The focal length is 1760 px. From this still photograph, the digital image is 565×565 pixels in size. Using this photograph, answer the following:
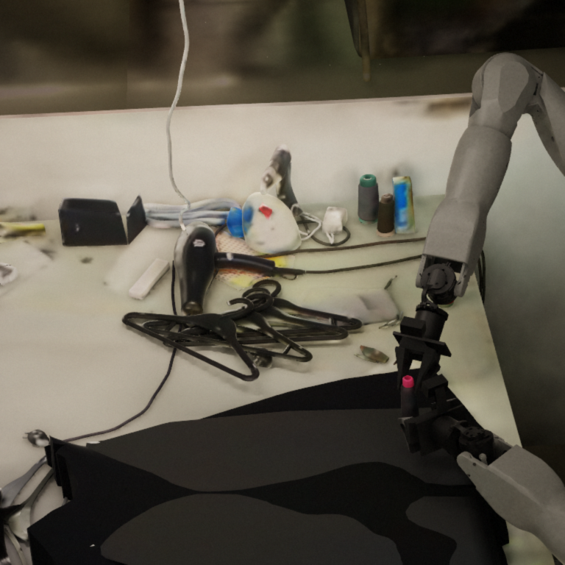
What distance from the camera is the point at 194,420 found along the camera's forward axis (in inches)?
135.85

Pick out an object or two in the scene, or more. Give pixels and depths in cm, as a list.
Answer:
- small black container [90, 213]: 405.4 cm
- black garment [207, 466]: 332.0 cm
- black pink cylinder [408, 400]: 327.4 cm

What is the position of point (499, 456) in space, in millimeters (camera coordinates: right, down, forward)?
(386, 309, 3130)

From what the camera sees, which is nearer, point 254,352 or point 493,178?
point 493,178

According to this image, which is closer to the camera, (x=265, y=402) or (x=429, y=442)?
(x=429, y=442)

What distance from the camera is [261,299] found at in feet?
12.642

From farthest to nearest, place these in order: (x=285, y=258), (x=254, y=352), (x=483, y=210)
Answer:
(x=285, y=258)
(x=254, y=352)
(x=483, y=210)

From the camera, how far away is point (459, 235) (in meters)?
3.317

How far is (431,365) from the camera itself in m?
3.284

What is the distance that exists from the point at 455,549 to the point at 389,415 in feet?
1.354

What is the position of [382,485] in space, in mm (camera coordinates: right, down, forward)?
(187, 379, 3285)

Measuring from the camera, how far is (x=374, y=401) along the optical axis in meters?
3.530

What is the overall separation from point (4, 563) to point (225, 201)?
125.6 centimetres

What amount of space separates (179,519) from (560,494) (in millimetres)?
684

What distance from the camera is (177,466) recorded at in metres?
3.315

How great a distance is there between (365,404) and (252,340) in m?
0.322

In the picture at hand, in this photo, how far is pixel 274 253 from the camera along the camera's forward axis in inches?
157.94

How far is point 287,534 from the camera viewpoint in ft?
10.360
